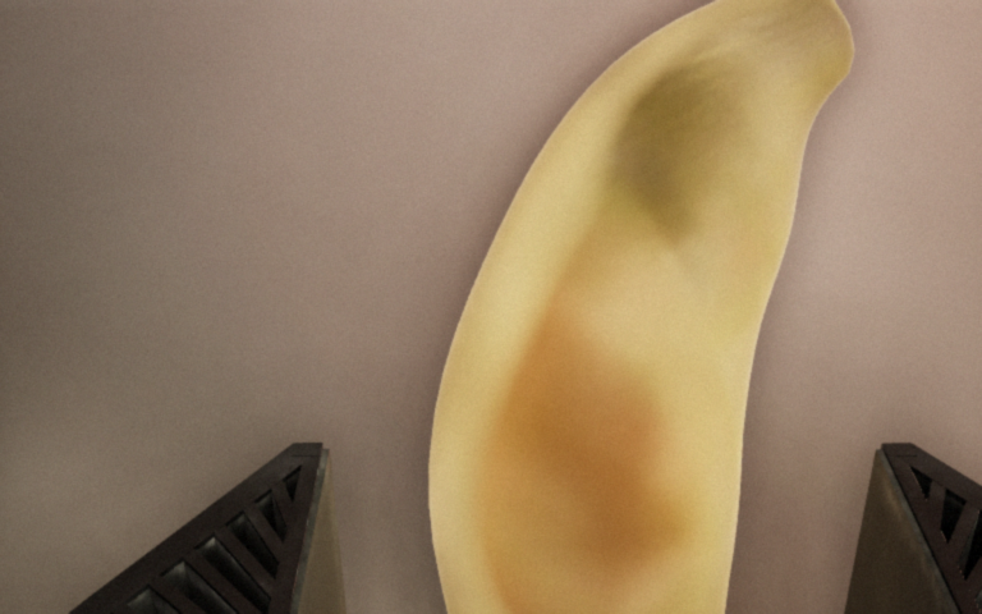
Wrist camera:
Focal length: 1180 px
Question: camera view, up or down, to get the fingers pointed at the spot at (740, 4)
Answer: up

Question: How far do you have to raise or lower the gripper, in its own frame, to point straight at the spot at (716, 10) (centimeters)? Positive means down.
Answer: -4.9

Question: How much up or down, in end-effector terms, separates the jaws' aim from the spot at (602, 90) (centimeters)? Positive means down.
Answer: -4.2

Question: how much further does the gripper need to advance to be level with the spot at (602, 90)
Measure in centimeters.
Answer: 0.5

Question: Along the approach direction, how far is the spot at (740, 4) past the fingertips (centimeters)?
Answer: 0.5

Question: What left-right shift would put the TCP in line with the spot at (740, 4) (centimeters)? Count right as positive.
Answer: 0.9

Question: lateral offset of the spot at (716, 10) from the gripper fingers (centimeters)? Count right as positive.
Answer: 0.8

